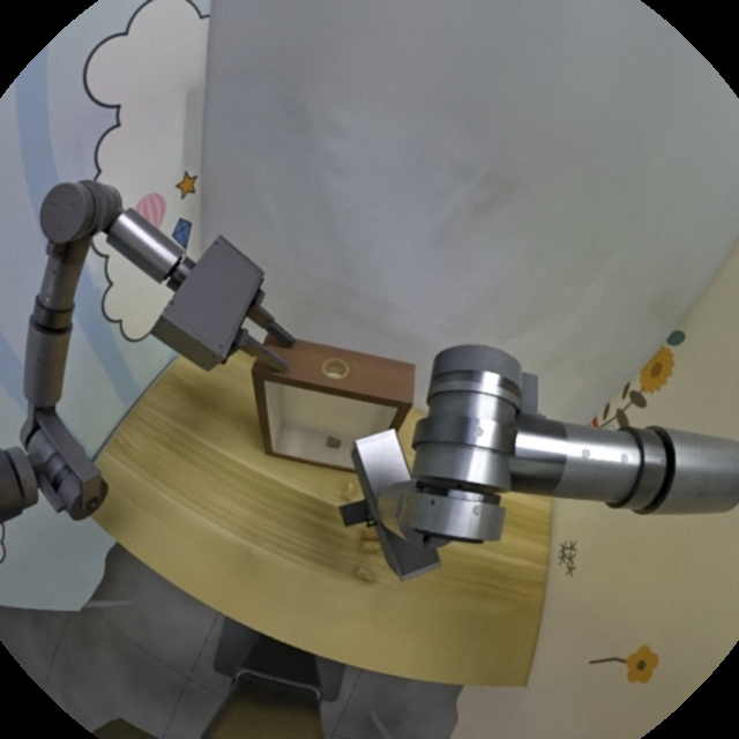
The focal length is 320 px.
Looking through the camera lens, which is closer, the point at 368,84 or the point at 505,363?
the point at 505,363

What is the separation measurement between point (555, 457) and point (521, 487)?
24 mm

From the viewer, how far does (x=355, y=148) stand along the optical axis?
0.407 metres

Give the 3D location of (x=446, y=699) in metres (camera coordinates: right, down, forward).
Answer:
(0.321, 1.379, 0.772)

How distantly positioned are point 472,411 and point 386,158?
43.4 centimetres

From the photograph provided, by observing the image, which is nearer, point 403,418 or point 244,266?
point 244,266

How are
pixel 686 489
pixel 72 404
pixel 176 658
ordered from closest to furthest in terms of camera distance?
pixel 686 489, pixel 72 404, pixel 176 658

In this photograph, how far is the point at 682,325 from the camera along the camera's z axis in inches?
14.17

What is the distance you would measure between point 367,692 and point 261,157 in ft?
5.520

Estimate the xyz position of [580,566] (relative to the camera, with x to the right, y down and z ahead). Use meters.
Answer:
(0.423, 0.395, 0.447)

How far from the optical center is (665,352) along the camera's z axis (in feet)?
1.315

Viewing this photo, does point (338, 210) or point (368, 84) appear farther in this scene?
point (338, 210)

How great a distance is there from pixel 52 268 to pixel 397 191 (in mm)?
478

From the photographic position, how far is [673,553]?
24.7 centimetres

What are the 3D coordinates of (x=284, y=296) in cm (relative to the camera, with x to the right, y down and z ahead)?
(-17.9, -15.5, 63.9)

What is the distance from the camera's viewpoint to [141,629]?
0.712 meters

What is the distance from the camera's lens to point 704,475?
0.108 m

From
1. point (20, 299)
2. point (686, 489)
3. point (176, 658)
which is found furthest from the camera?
point (176, 658)

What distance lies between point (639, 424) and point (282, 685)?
79.1 cm

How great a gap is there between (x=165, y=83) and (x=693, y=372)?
98.9 centimetres

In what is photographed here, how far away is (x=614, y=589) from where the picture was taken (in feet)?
1.075

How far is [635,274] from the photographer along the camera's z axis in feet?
1.202

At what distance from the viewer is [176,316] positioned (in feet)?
0.882
